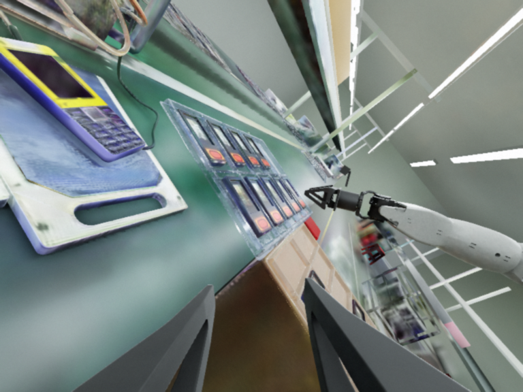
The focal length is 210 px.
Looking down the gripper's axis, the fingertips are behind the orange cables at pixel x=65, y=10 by 9.7 centimetres.
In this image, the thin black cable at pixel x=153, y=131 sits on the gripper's left.
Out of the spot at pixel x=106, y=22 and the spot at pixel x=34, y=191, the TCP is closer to the spot at pixel x=34, y=191.
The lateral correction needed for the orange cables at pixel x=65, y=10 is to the left.
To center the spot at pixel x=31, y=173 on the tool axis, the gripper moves 16.6 centimetres left and 4.4 centimetres up.
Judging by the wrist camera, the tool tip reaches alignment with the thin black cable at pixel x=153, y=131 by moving up.
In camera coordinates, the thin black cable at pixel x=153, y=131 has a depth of 30.9 centimetres.
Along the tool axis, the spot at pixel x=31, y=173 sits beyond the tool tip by 7.0 centimetres.
